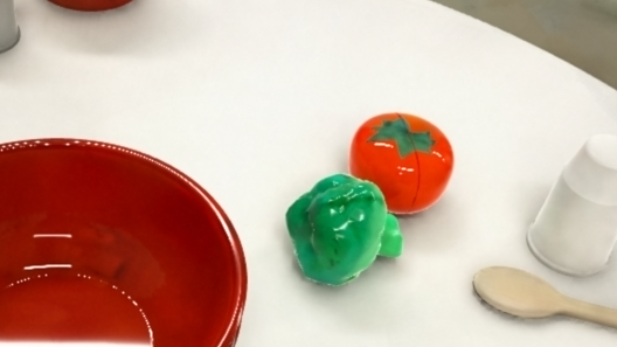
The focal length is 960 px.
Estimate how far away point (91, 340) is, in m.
0.430
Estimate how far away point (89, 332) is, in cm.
43.3
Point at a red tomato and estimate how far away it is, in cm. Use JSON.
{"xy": [425, 168], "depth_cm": 50.7}
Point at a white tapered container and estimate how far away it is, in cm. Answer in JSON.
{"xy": [564, 236], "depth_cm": 50.2}
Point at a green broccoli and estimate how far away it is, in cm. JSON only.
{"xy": [335, 220], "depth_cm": 46.3}
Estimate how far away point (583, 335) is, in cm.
48.4
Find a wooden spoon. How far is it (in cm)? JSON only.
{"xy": [524, 295], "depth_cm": 49.7}
